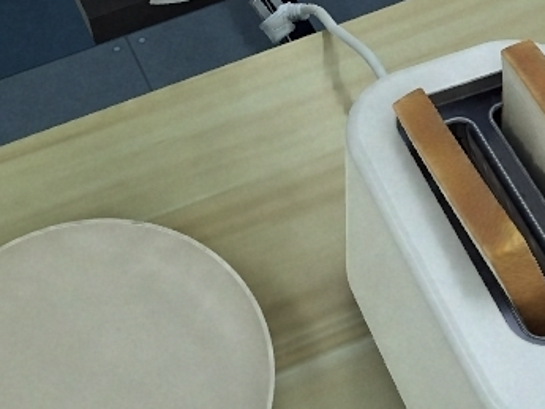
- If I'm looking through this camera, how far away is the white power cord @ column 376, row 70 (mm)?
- 732 millimetres
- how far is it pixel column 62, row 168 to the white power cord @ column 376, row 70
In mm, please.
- 223 millimetres
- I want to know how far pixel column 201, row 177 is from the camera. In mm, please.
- 763 millimetres
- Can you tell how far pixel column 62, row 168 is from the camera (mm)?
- 775 millimetres
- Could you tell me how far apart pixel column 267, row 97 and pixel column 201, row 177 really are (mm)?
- 81 millimetres
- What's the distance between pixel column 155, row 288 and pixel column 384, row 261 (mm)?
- 185 millimetres
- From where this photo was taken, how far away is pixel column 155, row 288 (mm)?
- 709 millimetres
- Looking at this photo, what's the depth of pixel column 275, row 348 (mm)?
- 687 millimetres
